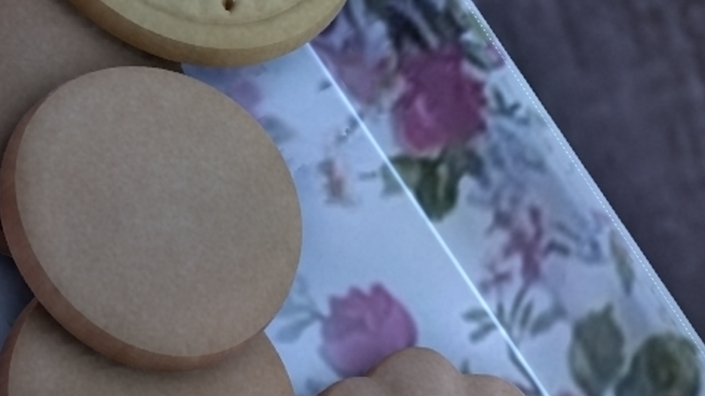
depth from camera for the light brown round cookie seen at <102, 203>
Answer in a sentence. The distance between the lens and the light brown round cookie seen at <102, 203> is 55.8 cm.
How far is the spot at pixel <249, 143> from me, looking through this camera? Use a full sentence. The camera's distance to the spot at pixel <249, 143> comes out to 57.3 cm.
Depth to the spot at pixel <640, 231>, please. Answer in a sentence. The spot at pixel <640, 231> is at a depth of 61.8 cm.
